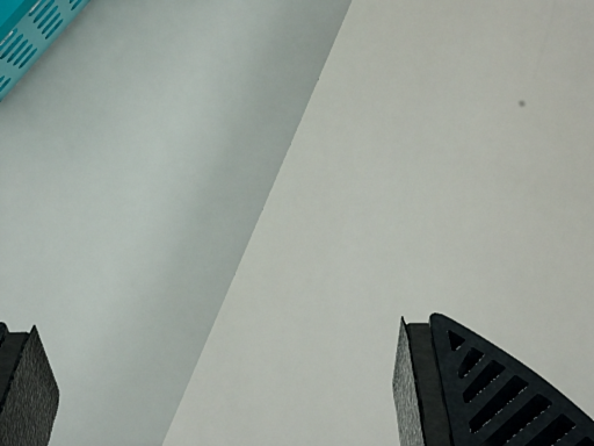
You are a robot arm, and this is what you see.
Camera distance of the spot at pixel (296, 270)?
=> ~0.388 m.
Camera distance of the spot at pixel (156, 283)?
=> ~0.488 m.
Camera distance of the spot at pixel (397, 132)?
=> ~0.399 m.
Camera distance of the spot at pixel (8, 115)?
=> ~0.482 m.
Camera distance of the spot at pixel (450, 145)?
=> ~0.402 m.
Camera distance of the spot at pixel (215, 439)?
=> ~0.378 m.
